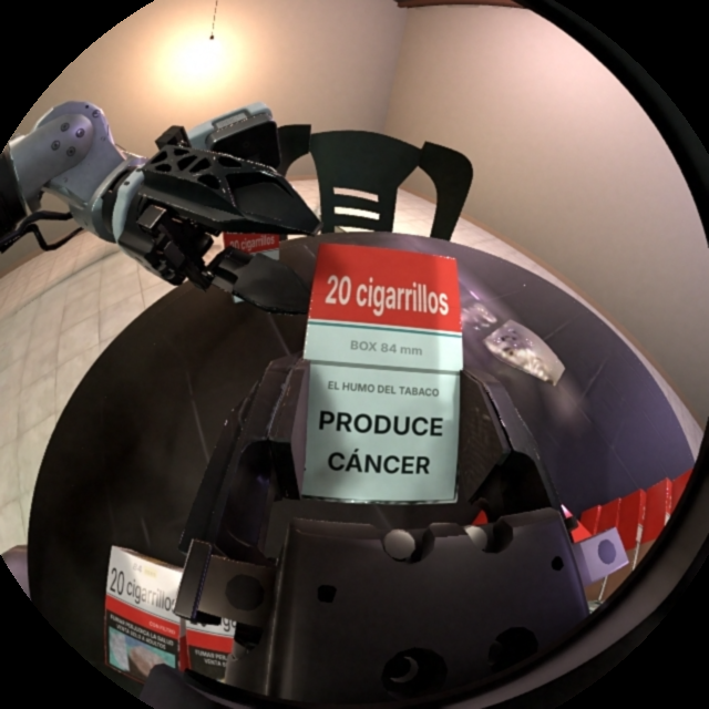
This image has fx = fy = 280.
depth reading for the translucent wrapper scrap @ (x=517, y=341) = 30.1 centimetres
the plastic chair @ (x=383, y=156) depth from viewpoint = 60.2 centimetres
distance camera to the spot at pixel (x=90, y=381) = 19.0 centimetres
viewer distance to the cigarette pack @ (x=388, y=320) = 9.5 centimetres
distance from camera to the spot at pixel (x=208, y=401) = 20.6 centimetres
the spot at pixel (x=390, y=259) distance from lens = 10.1 centimetres
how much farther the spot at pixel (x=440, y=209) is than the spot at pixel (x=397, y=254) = 55.4 centimetres
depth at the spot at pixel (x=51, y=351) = 94.6 centimetres
